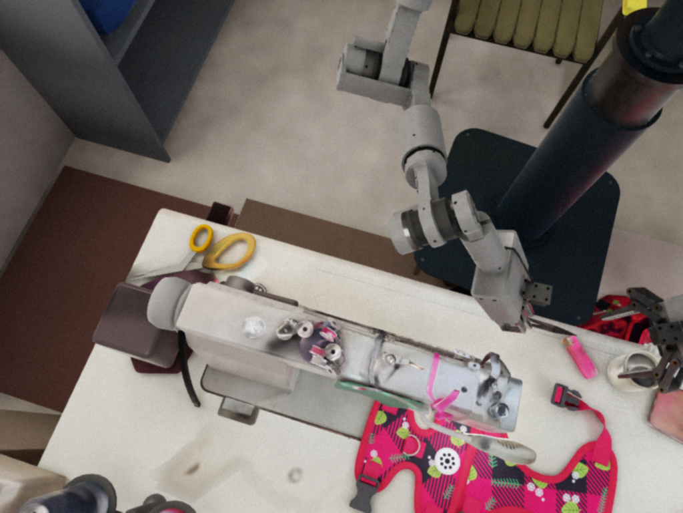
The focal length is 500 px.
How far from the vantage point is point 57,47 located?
1.343m

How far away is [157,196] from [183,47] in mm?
585

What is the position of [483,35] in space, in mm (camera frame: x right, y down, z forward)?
(436, -677, 1517)

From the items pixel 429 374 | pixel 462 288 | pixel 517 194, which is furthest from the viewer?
pixel 462 288

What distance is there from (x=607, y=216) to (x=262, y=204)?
1.118 m

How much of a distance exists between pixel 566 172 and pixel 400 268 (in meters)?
0.704

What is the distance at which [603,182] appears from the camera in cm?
152.6

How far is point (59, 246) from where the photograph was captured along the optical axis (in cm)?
170.0

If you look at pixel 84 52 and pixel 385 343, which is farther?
pixel 84 52

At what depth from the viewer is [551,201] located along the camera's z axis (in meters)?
1.204

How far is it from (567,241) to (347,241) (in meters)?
0.698

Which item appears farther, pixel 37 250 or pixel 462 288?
pixel 37 250

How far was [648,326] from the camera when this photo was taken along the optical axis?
1.486 meters

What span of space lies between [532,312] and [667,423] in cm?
28.2

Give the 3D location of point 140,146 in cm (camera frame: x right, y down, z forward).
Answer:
(-71.4, -39.0, 176.1)

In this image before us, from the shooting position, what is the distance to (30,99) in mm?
1598

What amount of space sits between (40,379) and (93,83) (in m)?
0.919

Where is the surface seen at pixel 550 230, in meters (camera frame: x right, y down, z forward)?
(0.613, -0.075, 1.454)

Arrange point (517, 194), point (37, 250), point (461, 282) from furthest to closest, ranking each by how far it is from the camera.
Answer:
point (37, 250) → point (461, 282) → point (517, 194)

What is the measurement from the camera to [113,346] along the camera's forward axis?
71.8 centimetres

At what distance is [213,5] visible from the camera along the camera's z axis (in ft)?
6.377

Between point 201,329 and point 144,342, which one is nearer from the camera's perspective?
point 201,329

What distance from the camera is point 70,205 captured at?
1.755 metres
